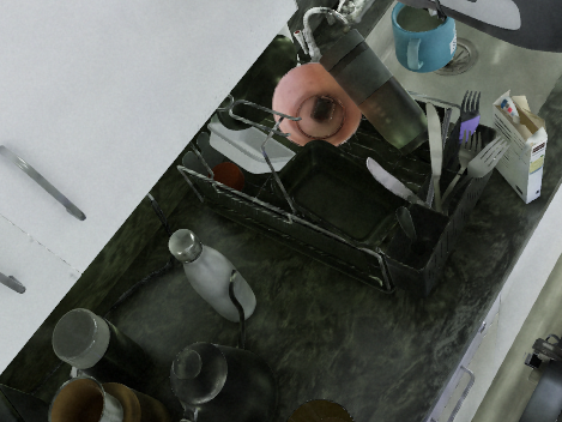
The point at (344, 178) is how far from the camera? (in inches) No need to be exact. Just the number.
38

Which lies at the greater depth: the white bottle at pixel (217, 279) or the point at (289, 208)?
point at (289, 208)

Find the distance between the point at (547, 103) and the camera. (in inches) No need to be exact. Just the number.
43

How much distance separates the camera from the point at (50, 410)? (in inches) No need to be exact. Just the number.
33

